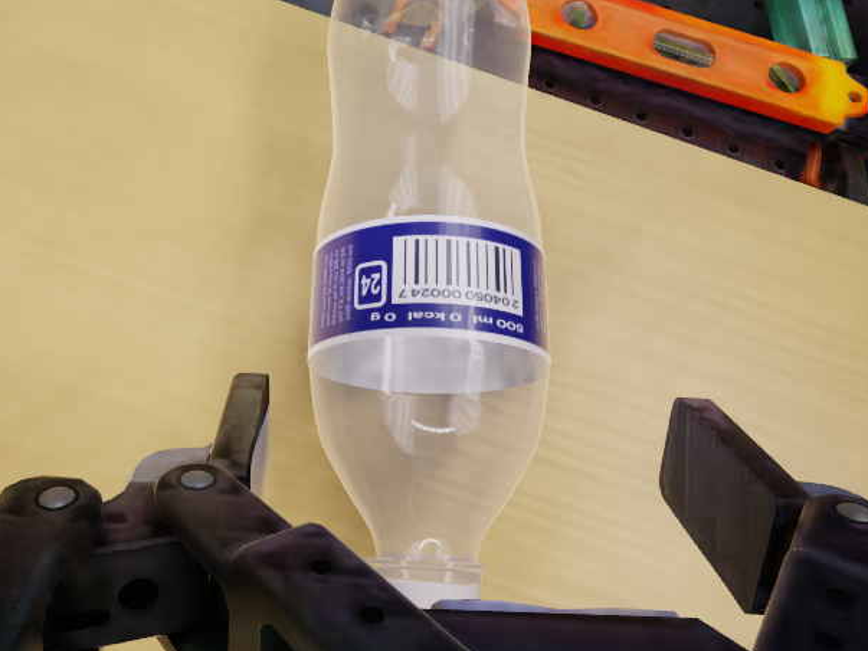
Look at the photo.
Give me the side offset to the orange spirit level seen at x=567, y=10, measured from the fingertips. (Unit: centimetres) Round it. Around 9 cm right.
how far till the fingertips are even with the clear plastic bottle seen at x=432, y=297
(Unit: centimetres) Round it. The clear plastic bottle seen at x=432, y=297 is 3 cm ahead.
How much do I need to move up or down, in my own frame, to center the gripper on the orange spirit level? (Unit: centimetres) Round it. You need 8 cm up.
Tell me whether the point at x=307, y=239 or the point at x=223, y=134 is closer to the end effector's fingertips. My pick is the point at x=307, y=239.
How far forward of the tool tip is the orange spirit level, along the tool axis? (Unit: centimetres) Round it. It's 28 cm.
